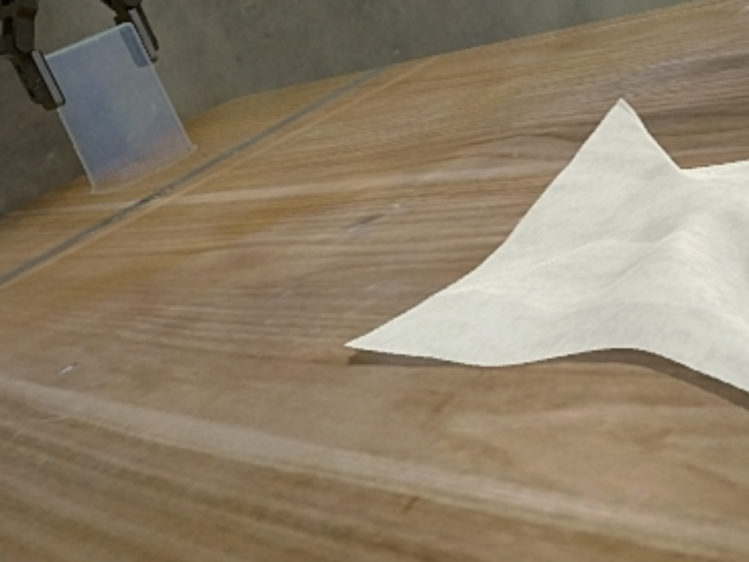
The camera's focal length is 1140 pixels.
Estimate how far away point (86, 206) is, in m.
0.75
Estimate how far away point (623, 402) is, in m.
0.25
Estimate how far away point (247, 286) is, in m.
0.44
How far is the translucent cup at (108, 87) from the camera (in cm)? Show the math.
Actual size: about 9.5 cm
Opposite edges: (87, 38), (146, 176)
Apparent size = sqrt((146 - 87)^2 + (176 - 38)^2) = 150 px
Depth = focal length * actual size / apparent size = 1140 * 9.5 / 150 = 72.2 cm
